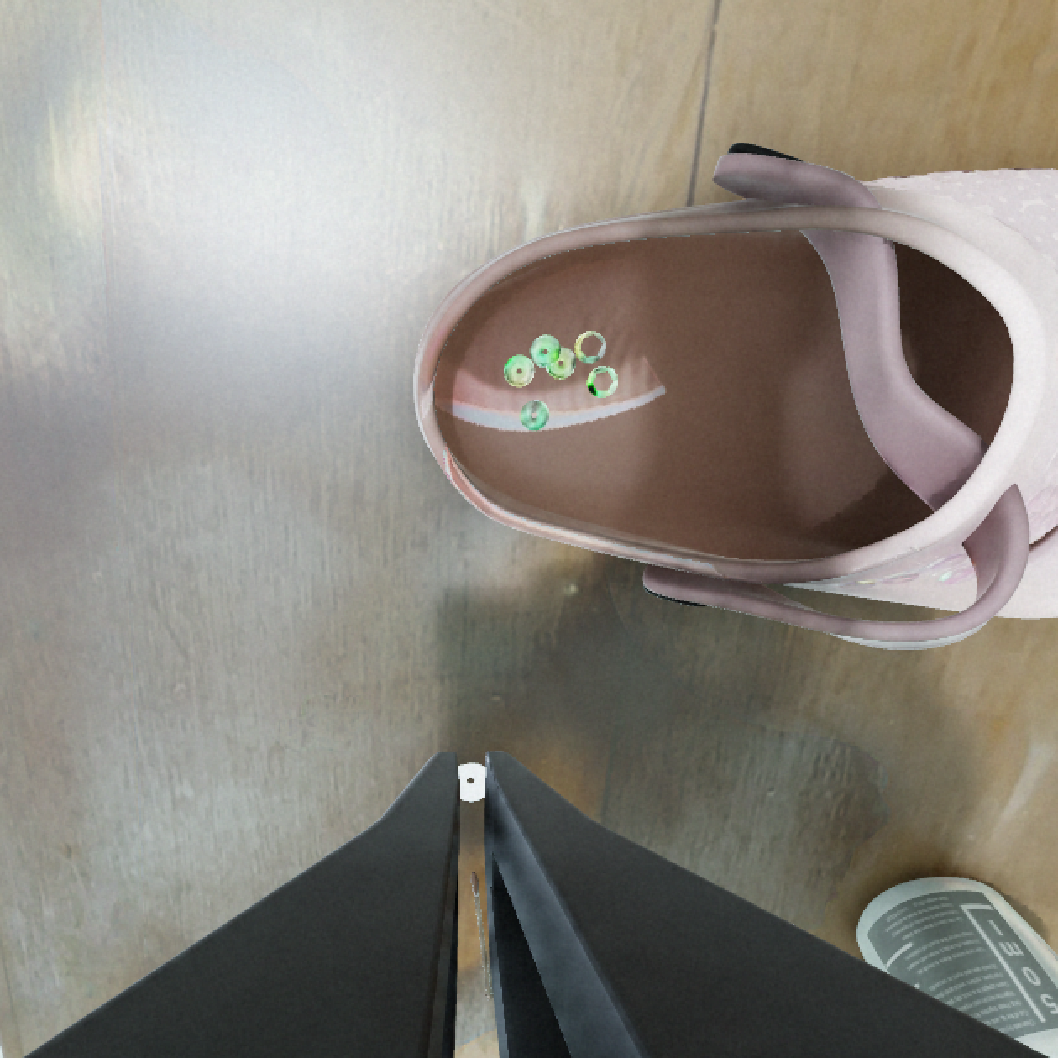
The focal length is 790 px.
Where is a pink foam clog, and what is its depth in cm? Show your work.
Position in the image: (877, 331)
Edges: (738, 611), (775, 151)
Span in the image = √((775 - 738)² + (611 - 151)²) = 461 px
Actual span ≈ 7.1 cm
Depth = focal length × actual span / span in the image = 790 × 7.1 / 461 = 12.2 cm
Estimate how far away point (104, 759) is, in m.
0.207
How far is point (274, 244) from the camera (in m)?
0.162
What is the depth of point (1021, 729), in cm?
19.6
